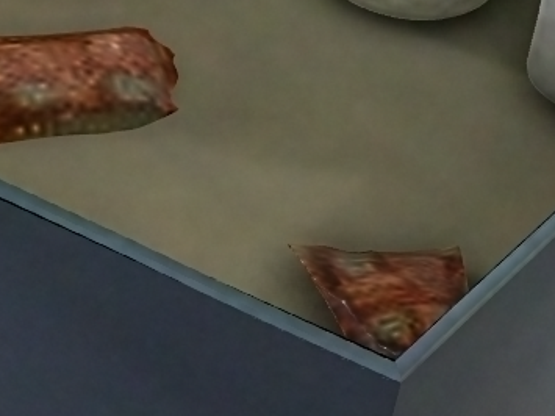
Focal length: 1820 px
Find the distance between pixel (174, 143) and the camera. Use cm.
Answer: 41.6 cm
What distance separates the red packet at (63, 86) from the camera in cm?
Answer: 41.8 cm
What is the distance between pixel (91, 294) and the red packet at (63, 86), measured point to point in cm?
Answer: 18.1 cm
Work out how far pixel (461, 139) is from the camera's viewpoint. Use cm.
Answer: 43.2 cm
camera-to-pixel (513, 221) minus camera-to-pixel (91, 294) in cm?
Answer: 17.3 cm
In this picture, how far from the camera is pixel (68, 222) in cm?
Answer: 23.5 cm
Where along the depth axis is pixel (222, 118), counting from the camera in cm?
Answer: 42.5 cm
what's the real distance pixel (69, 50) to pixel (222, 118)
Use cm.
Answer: 4.0 cm
